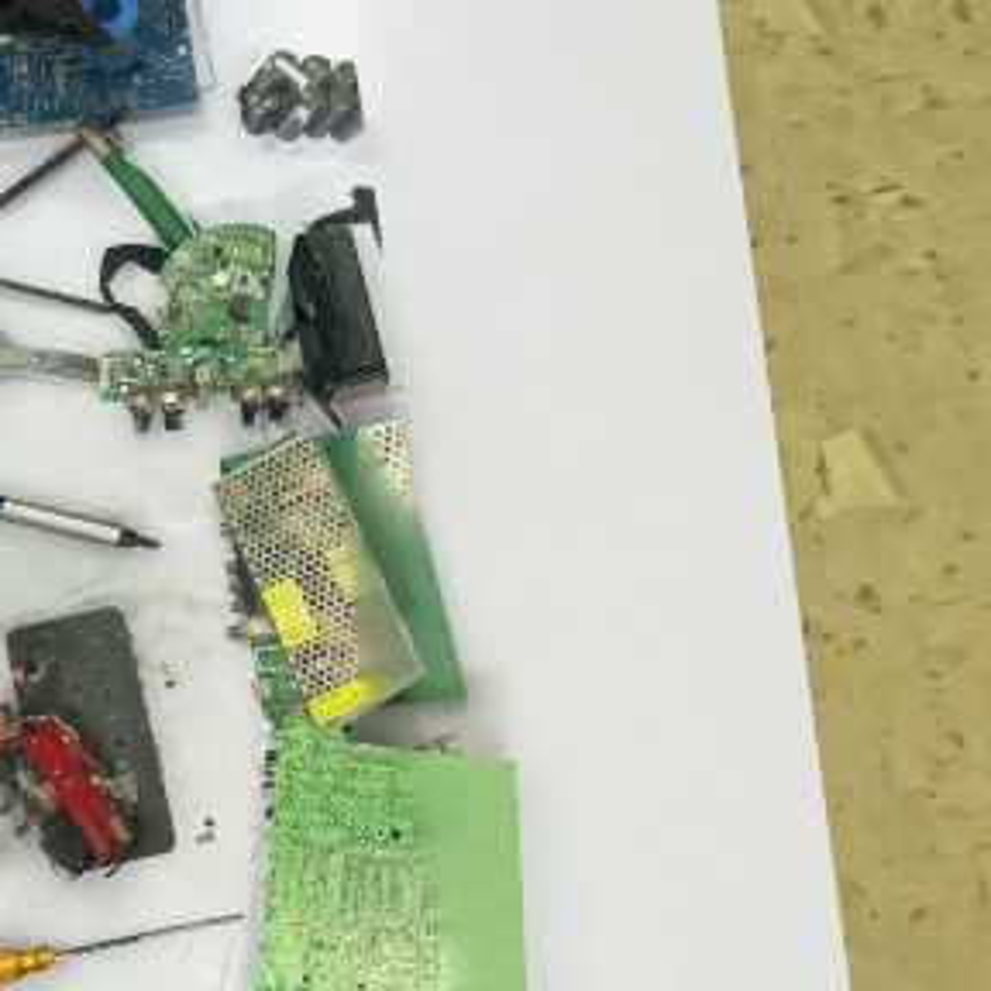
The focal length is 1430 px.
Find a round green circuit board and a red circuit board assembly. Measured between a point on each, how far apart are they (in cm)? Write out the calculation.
Round green circuit board: pixel (225, 290), depth ≈ 100.7 cm
Red circuit board assembly: pixel (36, 779), depth ≈ 95.5 cm
Gap in the image plane ≈ 35.5 cm
Depth gap = 100.7 - 95.5 = 5.2 cm
Distance = sqrt(gap in the image plane^2 + depth gap^2) = sqrt(35.5^2 + 5.2^2) = 35.9 cm
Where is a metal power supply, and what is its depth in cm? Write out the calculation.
Pixel: (314, 552)
Opposite edges: (257, 454), (374, 708)
Size in pixels = sqrt((374 - 257)^2 + (708 - 454)^2) = 280 px
Real size ≈ 18.2 cm
Distance from the camera = focal length * real size / size in pixels = 1430 * 18.2 / 280 = 93.0 cm
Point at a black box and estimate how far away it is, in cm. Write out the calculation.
Pixel: (328, 342)
Opposite edges: (307, 234), (348, 398)
Size in pixels = sqrt((348 - 307)^2 + (398 - 234)^2) = 169 px
Real size ≈ 12.2 cm
Distance from the camera = focal length * real size / size in pixels = 1430 * 12.2 / 169 = 103.2 cm
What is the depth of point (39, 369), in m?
1.013
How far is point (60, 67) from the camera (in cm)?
103.5
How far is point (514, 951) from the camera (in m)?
0.888
